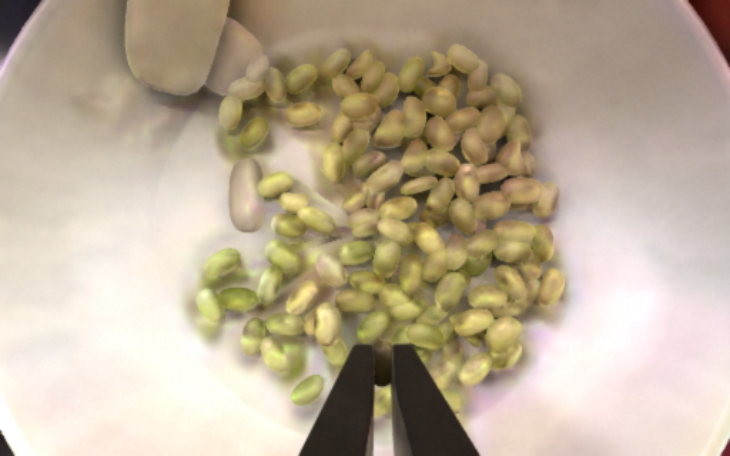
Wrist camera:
[INFO] the bean at (224, 264) left-right offset from the jaws (cm; use signs: + is left): 4.7
[INFO] the shelled beans at (411, 134) left/right of gripper: right
[INFO] jaw tips to the bean at (224, 264) forward along the gripper's axis (cm): 4.5
